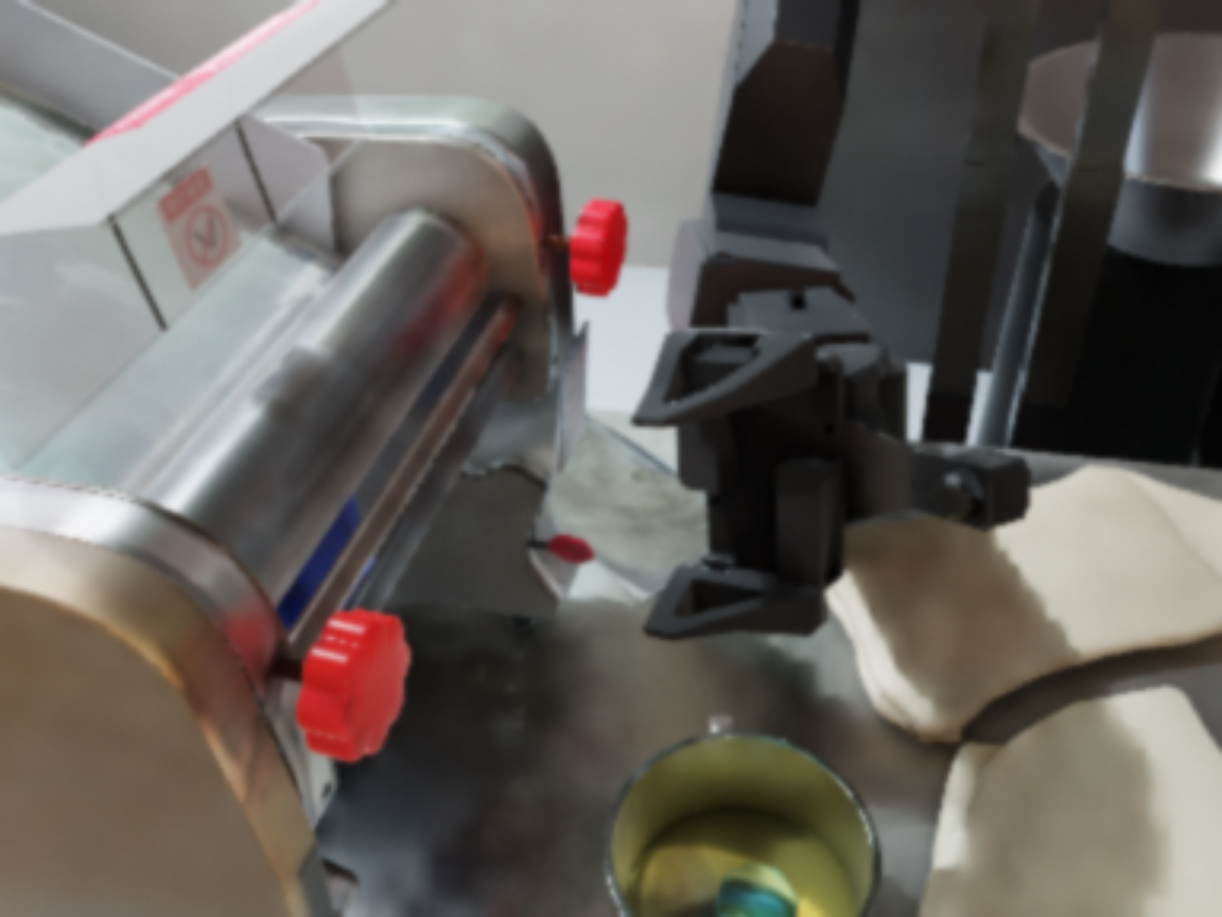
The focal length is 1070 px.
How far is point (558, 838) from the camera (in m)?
0.619
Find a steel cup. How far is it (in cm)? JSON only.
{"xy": [816, 832], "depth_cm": 58.8}
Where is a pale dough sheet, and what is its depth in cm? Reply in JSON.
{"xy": [946, 635], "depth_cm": 67.3}
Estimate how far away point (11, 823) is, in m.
0.413
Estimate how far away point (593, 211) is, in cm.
51.0
